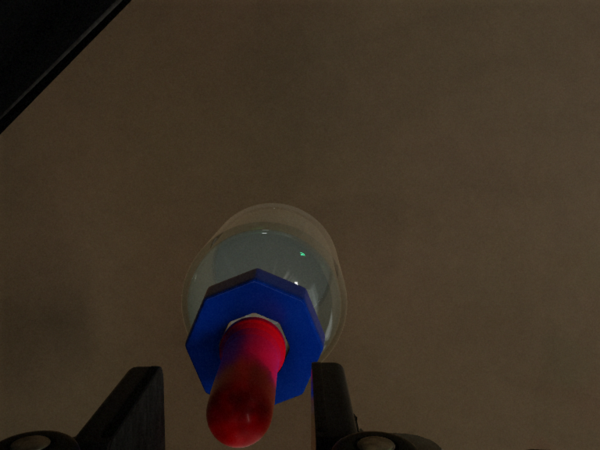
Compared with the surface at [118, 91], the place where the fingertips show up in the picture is lower.
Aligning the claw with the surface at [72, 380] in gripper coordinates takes 89 millimetres to the left and 48 millimetres down.
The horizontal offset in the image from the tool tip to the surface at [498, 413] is 99 millimetres to the right.
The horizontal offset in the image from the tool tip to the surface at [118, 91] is 63 millimetres to the left.
